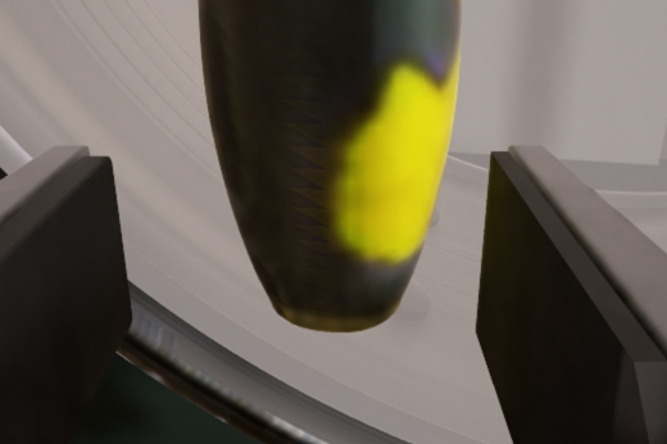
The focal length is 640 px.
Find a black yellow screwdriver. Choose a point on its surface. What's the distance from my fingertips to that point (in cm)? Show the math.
Where the fingertips would meet: at (300, 241), depth ≈ 7.8 cm
Black yellow screwdriver: at (344, 158), depth ≈ 6.7 cm
Forward = object depth − fingertip depth = 6.7 − 7.8 = -1.1 cm
Right of the fingertips ≈ 0.5 cm
Down from the fingertips ≈ -1.0 cm
Distance = √(forward² + right² + down²) = √((-1.1)² + 0.5² + (-1.0)²) = 1.6 cm
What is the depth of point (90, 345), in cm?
6.8
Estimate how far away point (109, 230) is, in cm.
7.3
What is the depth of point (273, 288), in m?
0.080
